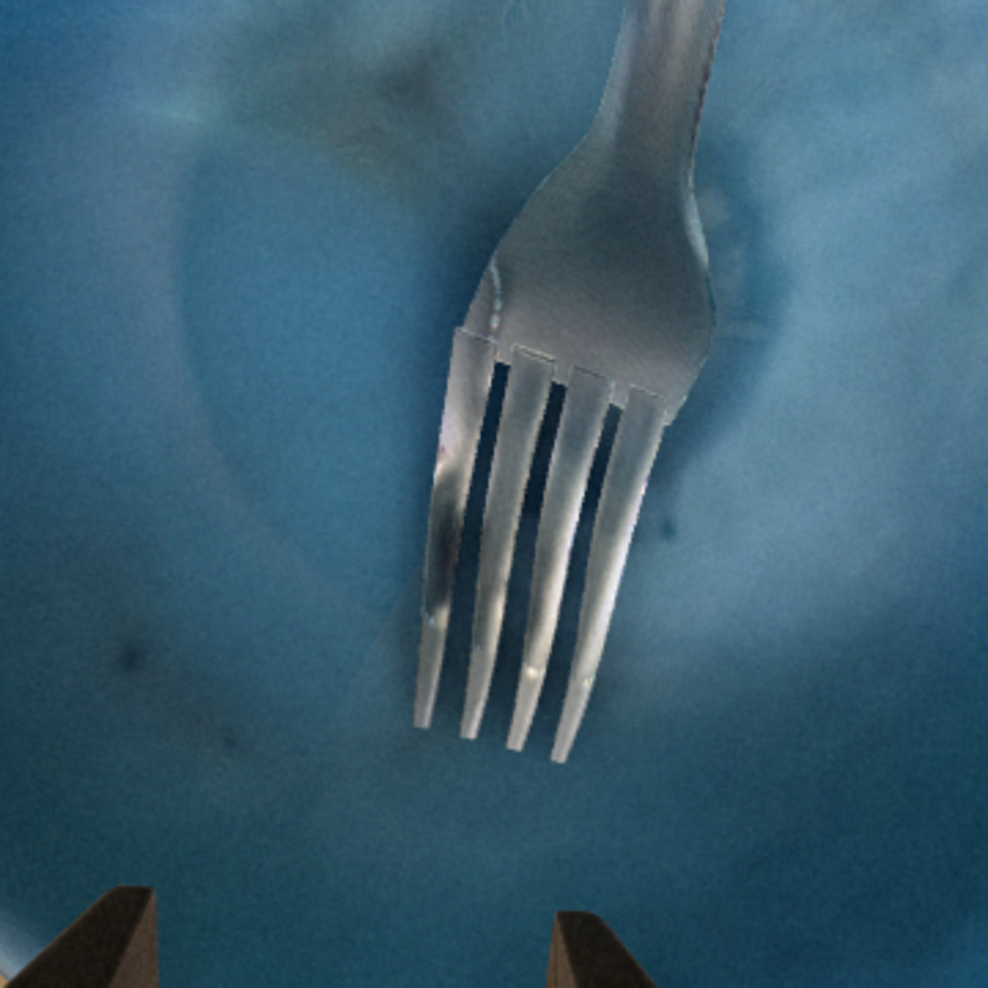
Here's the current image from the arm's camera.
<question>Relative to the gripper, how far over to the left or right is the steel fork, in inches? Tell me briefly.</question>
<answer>Close to 0.9 inches right.</answer>
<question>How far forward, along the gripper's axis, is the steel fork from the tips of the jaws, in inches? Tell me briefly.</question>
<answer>2.6 inches in the pointing direction.</answer>
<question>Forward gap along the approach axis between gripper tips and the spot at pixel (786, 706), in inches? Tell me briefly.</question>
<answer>About 2.5 inches along the axis.</answer>
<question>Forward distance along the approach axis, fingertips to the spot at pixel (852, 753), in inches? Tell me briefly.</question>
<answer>Approx. 2.3 inches.</answer>
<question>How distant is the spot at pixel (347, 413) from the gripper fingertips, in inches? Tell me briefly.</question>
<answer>My estimate: 3.1 inches.</answer>
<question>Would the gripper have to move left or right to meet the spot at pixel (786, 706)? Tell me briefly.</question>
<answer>I'm going with right.</answer>
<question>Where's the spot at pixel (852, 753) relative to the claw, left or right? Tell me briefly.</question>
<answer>Should be right.</answer>
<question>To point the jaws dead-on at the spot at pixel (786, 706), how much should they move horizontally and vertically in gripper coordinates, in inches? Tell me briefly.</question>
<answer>The gripper should go 1.8 inches right and 0.8 inches down.</answer>
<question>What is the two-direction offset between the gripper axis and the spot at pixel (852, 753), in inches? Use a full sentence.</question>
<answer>It's 2.0 inches right and 0.9 inches down in the gripper's frame.</answer>
